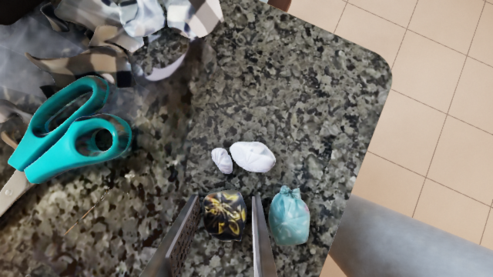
Between the pale checkered scrap at (149, 19) and the teal handled scissors at (41, 144), my fingertips are closest to the teal handled scissors.
Along the gripper's pointing direction, the point at (430, 249) lies ahead of the fingertips by 0.038 m.
The left/right displacement of the point at (430, 249) relative to the tool tip is 0.260 m to the right.
The axial distance from the jaws to the point at (363, 255) is 0.076 m.
In the wrist camera image, pointing straight at the point at (53, 8) requires the gripper to move up.
To aim the arm at the point at (363, 255), jog it 0.216 m to the right and 0.165 m down.
